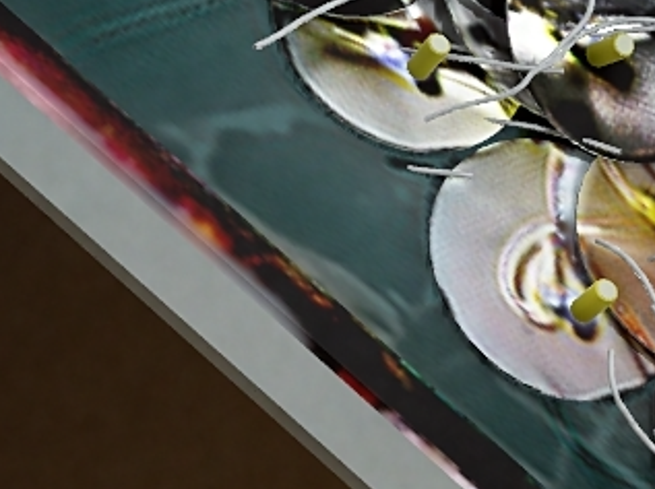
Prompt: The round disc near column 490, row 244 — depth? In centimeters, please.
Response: 65.3 cm

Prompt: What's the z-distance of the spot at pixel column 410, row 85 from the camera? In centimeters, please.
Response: 66.6 cm

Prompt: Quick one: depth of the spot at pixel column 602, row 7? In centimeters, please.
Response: 68.2 cm

